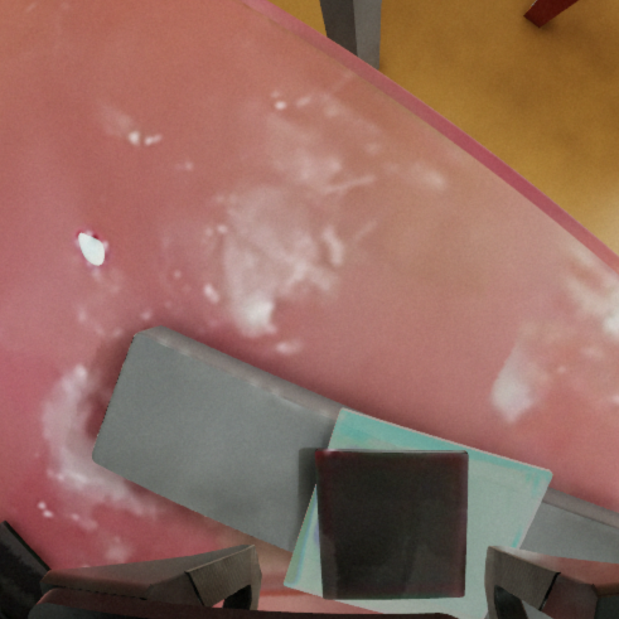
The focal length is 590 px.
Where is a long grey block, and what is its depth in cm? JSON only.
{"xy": [247, 462], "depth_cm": 19.0}
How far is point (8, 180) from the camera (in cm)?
20.0
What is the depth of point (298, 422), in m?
0.188
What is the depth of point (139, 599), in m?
0.081
